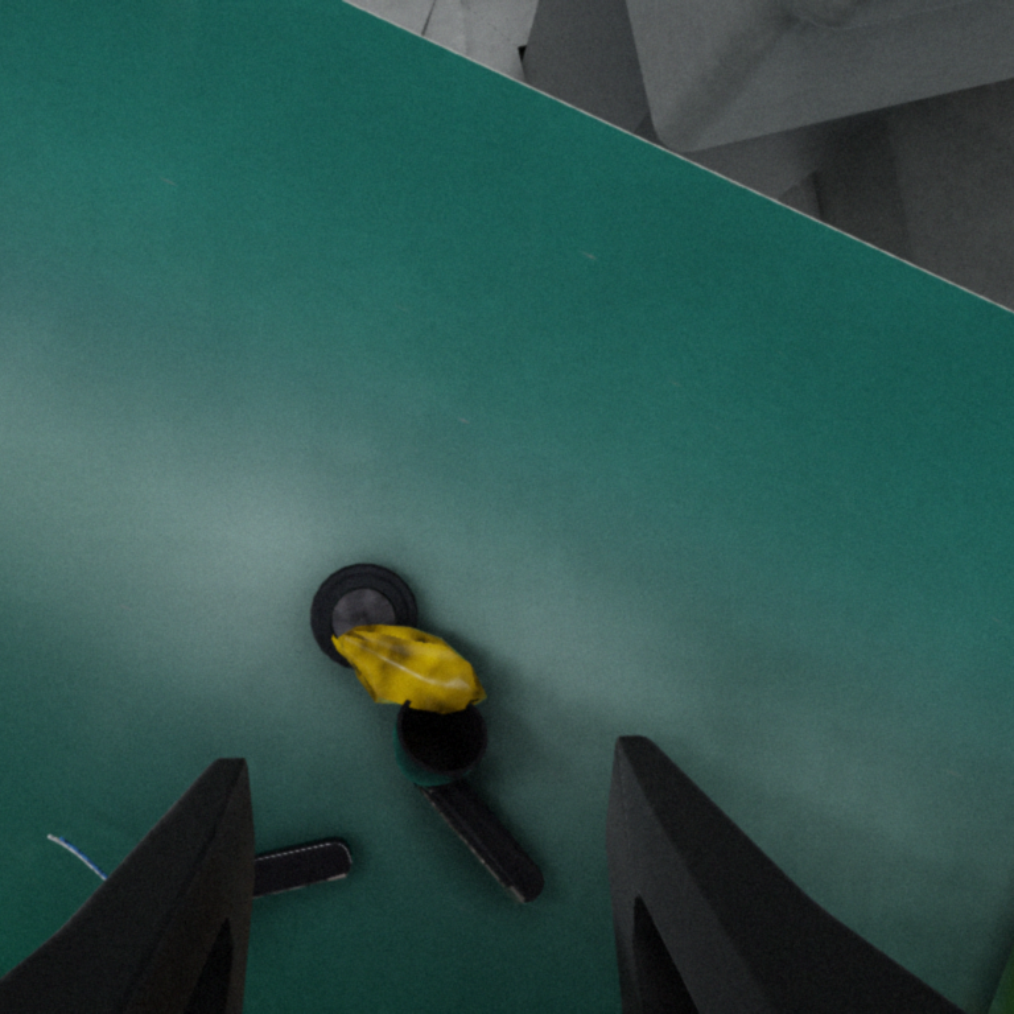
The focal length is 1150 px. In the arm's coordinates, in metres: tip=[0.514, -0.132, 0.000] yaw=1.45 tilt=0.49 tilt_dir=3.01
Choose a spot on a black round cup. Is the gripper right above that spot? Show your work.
Black round cup: at (376, 619)
Going straight down, the gripper lands at: (425, 691)
Offset right in the picture ≈ -0.007 m
Offset up in the picture ≈ 0.009 m
Picture right, in the arm's axes = (cos(yaw), sin(yaw)) = (cos(1.45), sin(1.45)) = (0.121, 0.993)
Picture up, in the arm's axes = (-sin(yaw), cos(yaw)) = (-0.993, 0.121)
Move = offset right × picture right + offset up × picture up = -0.007 × (0.121, 0.993) + 0.009 × (-0.993, 0.121) = (-0.010, -0.006) m
Goal = tip + move = (0.514, -0.132) + (-0.010, -0.006) = (0.504, -0.138) m
Length of the move = √((-0.010)² + (-0.006)²) = 0.012 m
Lined up (within 0.02 m)? 0.012 < 0.02, so yes
